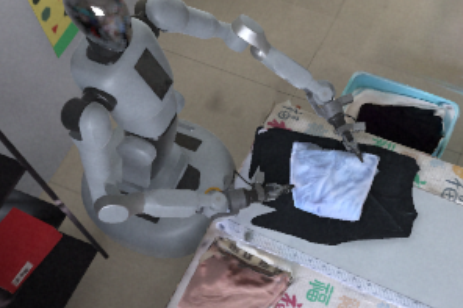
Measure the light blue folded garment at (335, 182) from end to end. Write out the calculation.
True size: about 28.4 cm
Endpoints: (291, 174), (368, 189)
Size in the image = sqrt((368 - 291)^2 + (189 - 174)^2) = 78 px
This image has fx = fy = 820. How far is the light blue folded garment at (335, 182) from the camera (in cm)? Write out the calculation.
Depth = focal length * true size / size in the image = 820 * 28.4 / 78 = 298.6 cm
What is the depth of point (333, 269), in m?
2.840
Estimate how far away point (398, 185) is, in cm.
296.0
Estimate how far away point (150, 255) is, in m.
3.289
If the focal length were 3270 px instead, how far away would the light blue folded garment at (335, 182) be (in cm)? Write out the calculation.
Depth = focal length * true size / size in the image = 3270 * 28.4 / 78 = 1190.6 cm
